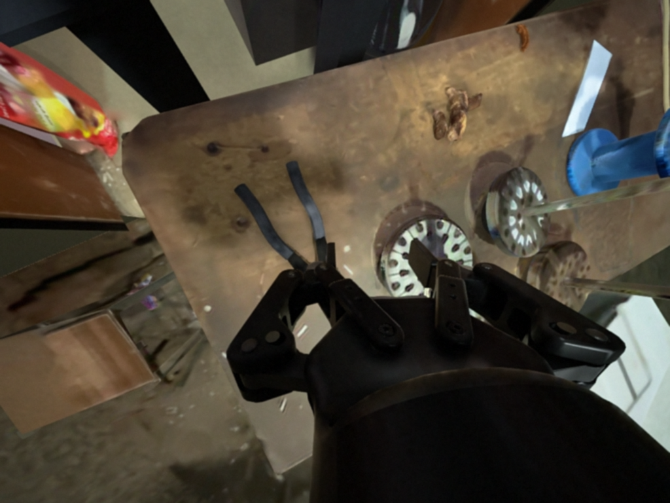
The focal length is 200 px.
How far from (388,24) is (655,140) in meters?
0.78

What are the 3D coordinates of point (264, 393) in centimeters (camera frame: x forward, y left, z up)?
(7.8, 2.7, -5.5)

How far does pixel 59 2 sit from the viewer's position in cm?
21.5

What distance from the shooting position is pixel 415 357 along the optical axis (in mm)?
69

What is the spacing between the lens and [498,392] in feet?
0.11

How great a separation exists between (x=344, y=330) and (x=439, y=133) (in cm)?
35.7

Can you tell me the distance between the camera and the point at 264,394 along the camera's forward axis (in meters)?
0.08

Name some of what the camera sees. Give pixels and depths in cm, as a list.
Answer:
- beige cable (666, 86): 41.7 cm
- snips (263, 217): 26.7 cm
- white strip (589, 78): 37.8 cm

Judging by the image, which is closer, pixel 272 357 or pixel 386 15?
pixel 272 357

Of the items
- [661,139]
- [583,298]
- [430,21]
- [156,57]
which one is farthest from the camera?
[430,21]

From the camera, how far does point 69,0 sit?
21.7 centimetres

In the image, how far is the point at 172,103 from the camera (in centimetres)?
45.7

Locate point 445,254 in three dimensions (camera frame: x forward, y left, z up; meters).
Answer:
(0.305, -0.166, -0.004)

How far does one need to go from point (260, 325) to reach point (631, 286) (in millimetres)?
513

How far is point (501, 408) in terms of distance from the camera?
0.106ft

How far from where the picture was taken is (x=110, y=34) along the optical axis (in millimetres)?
300

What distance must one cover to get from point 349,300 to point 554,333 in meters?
0.07

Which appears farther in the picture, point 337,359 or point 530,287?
point 530,287
